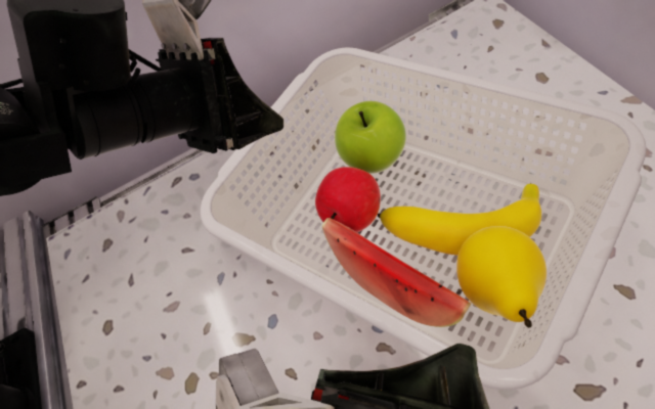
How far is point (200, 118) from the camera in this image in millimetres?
437

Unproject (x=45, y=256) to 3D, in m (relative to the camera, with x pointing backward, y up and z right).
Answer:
(-0.671, -0.071, -0.387)

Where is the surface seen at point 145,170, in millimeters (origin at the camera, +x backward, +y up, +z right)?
(-731, 51, -272)

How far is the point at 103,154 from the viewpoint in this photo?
0.68m

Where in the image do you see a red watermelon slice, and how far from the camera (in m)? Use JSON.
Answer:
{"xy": [443, 304], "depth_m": 0.407}

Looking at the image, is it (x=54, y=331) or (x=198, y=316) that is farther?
(x=54, y=331)

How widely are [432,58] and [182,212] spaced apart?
15.36 inches

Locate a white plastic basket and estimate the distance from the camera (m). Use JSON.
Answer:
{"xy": [599, 154], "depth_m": 0.442}

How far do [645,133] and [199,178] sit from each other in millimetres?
530

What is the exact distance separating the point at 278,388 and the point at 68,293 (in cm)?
30.5

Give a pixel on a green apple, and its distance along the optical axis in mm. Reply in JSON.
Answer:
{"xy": [374, 124], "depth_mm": 518}

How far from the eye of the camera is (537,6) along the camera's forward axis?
2.154ft

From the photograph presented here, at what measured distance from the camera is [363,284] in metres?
0.48

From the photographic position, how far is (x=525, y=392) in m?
0.42

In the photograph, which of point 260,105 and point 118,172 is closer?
point 260,105

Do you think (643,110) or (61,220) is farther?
(61,220)

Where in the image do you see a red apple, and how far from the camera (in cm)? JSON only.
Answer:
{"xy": [347, 185], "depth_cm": 49.2}

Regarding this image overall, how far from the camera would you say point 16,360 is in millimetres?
555

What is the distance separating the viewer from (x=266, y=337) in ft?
1.67

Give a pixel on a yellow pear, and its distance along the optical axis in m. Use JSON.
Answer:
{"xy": [492, 269], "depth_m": 0.399}

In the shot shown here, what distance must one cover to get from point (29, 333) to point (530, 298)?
54.7 centimetres

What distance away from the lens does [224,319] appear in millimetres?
531
